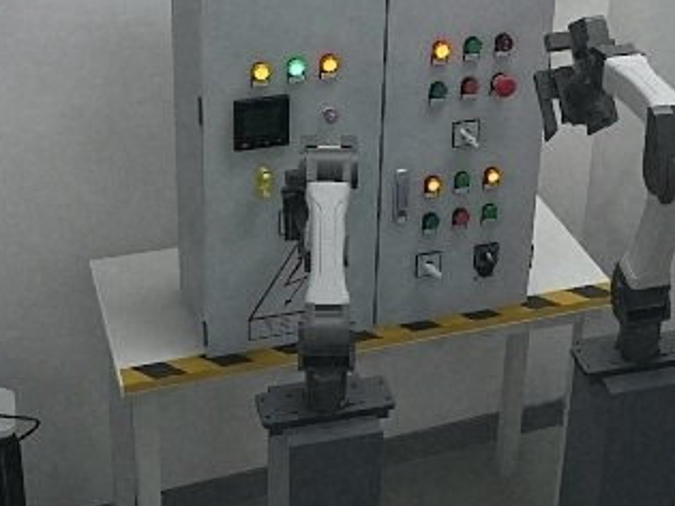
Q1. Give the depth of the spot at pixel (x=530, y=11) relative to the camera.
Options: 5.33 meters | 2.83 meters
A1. 2.83 meters

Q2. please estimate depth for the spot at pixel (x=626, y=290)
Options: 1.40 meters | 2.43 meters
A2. 2.43 meters

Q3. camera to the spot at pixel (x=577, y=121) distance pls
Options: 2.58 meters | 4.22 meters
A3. 2.58 meters

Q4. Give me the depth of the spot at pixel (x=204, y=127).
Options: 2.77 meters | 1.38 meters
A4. 2.77 meters

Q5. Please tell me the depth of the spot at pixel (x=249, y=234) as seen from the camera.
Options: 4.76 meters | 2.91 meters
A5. 2.91 meters

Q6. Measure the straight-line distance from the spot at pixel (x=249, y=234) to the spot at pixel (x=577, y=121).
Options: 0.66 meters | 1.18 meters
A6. 0.66 meters

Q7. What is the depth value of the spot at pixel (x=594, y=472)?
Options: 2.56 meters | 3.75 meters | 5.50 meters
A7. 2.56 meters

